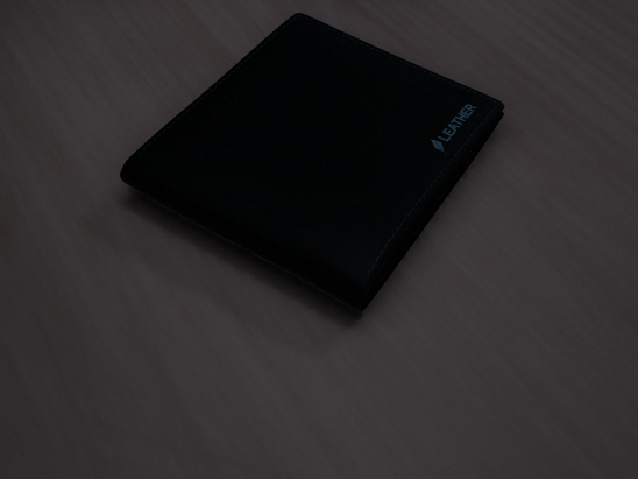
Q1. Looking at this photo, what's the depth of the black wallet at 380,136? Tell me briefly.
A1. 27.3 centimetres, roughly.

Q2. How far into the scene is pixel 331,262, counting from the camera? Tell me briefly.
A2. Looks like 23.5 centimetres.

Q3. Measure the straight-line distance from pixel 331,262 to the black wallet at 380,136. Tell me briefly.
A3. Roughly 6.1 centimetres.

Q4. Along the viewing direction, how far away is pixel 206,101? Answer in a sentence.
A4. Pixel 206,101 sits about 28.2 centimetres away.

Q5. If you stretched a string from pixel 378,124 straight to pixel 449,129, how long would it be? Tell me briefly.
A5. 2.6 centimetres

Q6. Give the depth of pixel 447,132 relative to the camera. Answer in a sentence.
A6. I'd say 27.6 centimetres.

